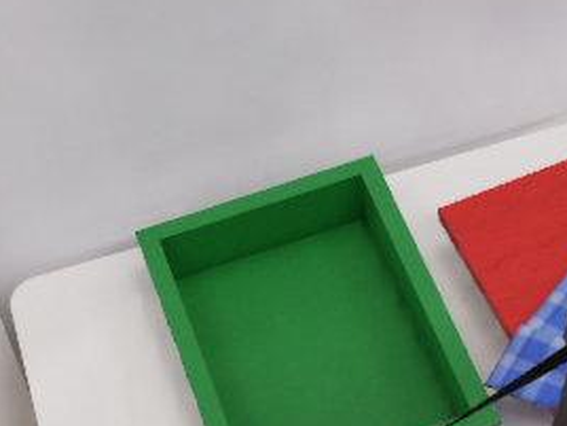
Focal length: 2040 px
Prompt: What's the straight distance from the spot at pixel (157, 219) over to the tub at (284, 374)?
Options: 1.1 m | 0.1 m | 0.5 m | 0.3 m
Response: 0.3 m

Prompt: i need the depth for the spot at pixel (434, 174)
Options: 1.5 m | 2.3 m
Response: 2.3 m

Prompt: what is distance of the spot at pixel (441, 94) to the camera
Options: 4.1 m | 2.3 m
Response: 2.3 m

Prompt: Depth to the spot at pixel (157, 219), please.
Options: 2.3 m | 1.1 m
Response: 2.3 m

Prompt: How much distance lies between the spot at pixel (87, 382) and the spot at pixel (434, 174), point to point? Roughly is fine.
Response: 0.5 m

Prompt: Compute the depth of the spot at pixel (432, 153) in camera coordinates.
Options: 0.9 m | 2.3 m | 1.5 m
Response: 2.3 m

